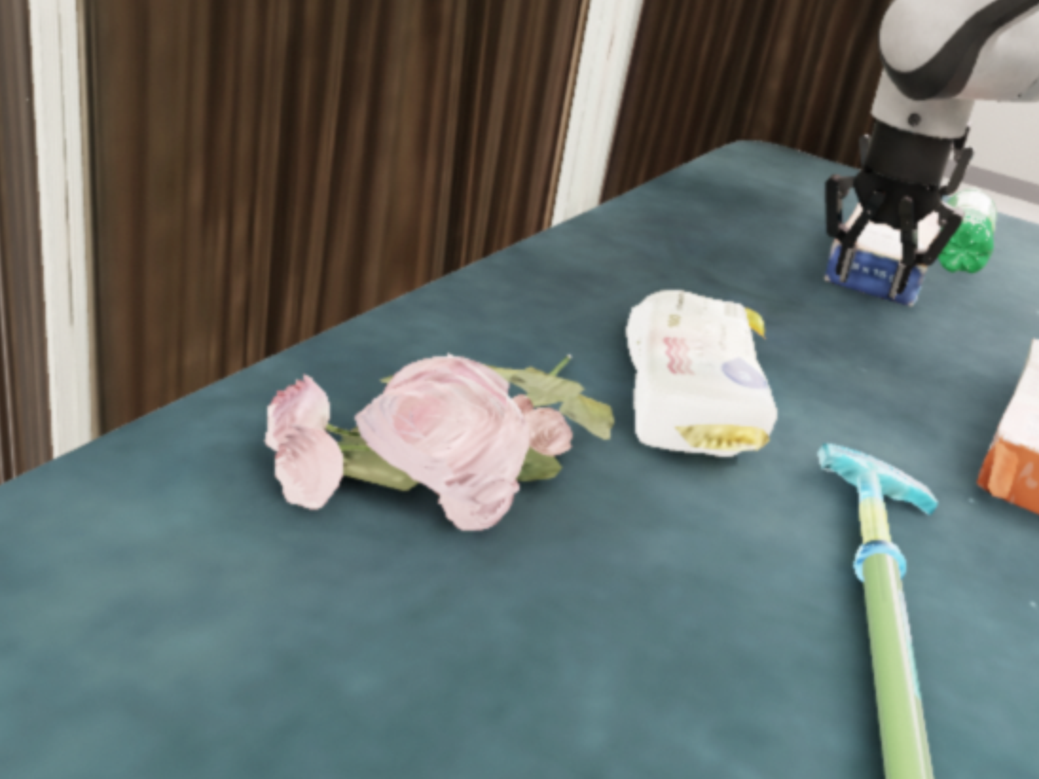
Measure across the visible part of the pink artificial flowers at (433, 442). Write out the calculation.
Real span ~ 18.4 cm
Endpoints: (265, 442), (568, 442)
Span in the image = 568 - 265 = 303 px
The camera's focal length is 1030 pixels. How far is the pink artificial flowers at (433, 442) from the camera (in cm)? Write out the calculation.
Depth = focal length * real span / span in the image = 1030 * 18.4 / 303 = 62.5 cm
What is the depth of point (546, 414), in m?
0.645
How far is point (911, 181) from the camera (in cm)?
96.3
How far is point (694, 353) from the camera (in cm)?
77.3
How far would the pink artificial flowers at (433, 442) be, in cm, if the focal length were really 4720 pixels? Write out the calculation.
Depth = focal length * real span / span in the image = 4720 * 18.4 / 303 = 286.6 cm
